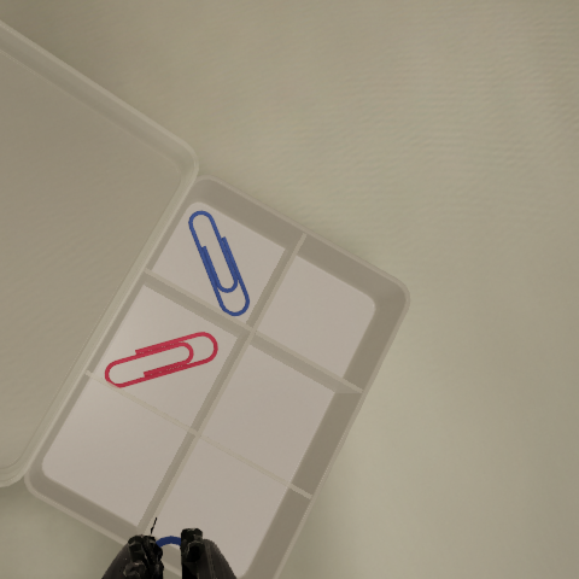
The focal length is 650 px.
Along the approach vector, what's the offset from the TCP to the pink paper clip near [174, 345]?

6.6 centimetres along the approach axis.

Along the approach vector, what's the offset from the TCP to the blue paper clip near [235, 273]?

7.6 centimetres along the approach axis.

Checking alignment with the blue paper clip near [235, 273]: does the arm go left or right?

Should be right.

